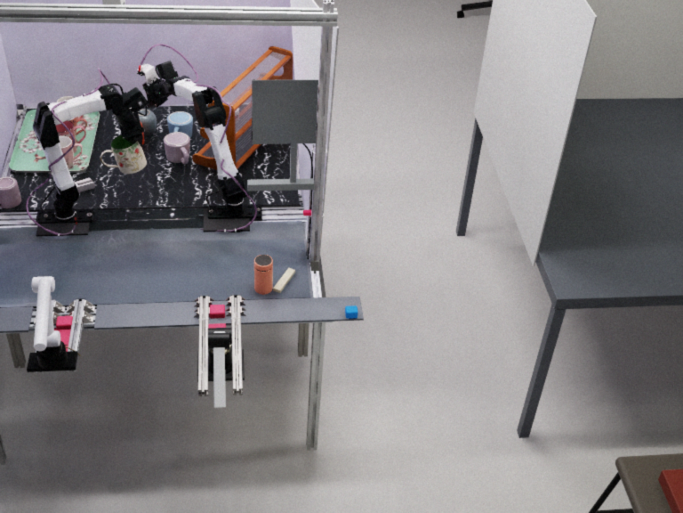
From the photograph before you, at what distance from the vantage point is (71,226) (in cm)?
339.6

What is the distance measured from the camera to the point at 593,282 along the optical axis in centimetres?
332.9

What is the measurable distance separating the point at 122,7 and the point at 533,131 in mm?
1555

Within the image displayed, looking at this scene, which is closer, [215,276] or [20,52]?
[215,276]

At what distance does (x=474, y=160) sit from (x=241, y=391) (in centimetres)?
197.4

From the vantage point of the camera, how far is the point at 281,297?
3188 mm

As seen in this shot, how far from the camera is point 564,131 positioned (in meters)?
3.122

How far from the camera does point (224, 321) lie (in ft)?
10.127

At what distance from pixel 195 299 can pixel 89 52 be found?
1.326m

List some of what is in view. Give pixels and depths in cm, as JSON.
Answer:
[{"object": "mauve mug", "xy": [177, 145], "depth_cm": 367.6}, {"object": "orange cylinder", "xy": [265, 272], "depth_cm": 312.3}, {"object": "cream mug", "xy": [132, 154], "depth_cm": 338.7}]

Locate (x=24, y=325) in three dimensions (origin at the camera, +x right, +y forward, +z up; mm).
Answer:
(-1016, 3022, -221)

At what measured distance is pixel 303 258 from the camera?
3.343 metres

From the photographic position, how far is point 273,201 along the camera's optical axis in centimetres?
358.0

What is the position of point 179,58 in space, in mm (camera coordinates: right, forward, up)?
(-678, 3939, 826)

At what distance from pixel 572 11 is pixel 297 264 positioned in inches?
49.01

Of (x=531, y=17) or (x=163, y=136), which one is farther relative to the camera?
(x=163, y=136)

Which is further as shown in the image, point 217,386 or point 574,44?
point 574,44

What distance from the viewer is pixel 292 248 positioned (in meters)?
3.383
